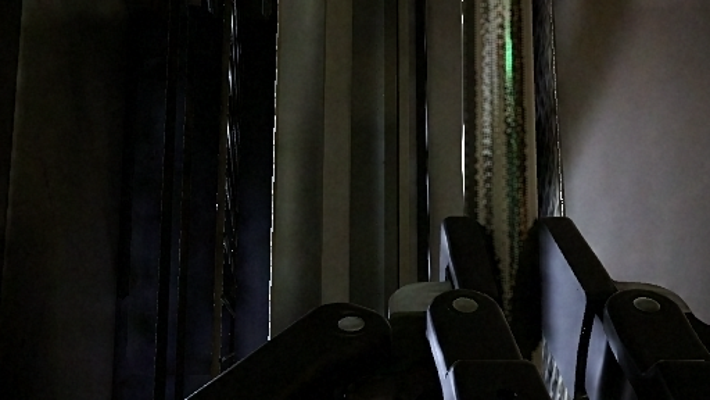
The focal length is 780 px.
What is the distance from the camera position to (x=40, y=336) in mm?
384

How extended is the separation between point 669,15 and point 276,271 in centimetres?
17.2

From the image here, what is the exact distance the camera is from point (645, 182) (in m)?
0.268

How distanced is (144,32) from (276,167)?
511 mm

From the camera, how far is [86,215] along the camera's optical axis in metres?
0.482

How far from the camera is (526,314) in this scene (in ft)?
0.508

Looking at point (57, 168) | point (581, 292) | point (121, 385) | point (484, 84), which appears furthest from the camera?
point (121, 385)

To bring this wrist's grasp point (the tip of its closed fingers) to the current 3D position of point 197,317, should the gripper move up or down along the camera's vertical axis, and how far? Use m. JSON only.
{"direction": "down", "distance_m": 0.078}

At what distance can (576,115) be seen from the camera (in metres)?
0.326

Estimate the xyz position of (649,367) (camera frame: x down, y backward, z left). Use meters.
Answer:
(0.023, -0.107, -0.040)

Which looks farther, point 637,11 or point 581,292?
point 637,11

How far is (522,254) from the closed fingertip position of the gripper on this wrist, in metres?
0.013

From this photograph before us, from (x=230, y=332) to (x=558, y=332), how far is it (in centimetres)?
46.3

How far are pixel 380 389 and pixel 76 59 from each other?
38.7 cm

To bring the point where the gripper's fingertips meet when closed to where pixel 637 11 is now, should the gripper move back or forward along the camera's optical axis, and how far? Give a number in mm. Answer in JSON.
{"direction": "forward", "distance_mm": 106}

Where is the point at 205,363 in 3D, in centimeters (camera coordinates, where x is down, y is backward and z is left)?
(12.5, -59.7, 11.4)

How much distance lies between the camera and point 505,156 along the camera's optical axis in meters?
0.160

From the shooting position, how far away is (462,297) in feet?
0.410

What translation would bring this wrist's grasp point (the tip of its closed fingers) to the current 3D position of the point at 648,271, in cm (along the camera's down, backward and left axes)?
(1.2, -9.5, -6.8)

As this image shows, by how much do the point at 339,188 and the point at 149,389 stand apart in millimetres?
459

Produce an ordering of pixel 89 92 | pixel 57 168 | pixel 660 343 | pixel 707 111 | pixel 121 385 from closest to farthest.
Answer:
pixel 660 343 < pixel 707 111 < pixel 57 168 < pixel 89 92 < pixel 121 385

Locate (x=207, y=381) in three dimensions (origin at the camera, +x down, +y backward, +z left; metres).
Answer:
(0.137, -0.588, 0.112)

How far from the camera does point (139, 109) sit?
2.025ft

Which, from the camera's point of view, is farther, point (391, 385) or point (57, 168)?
point (57, 168)

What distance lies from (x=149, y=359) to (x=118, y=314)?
0.135ft

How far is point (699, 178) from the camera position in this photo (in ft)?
0.772

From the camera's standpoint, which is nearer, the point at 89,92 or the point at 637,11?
the point at 637,11
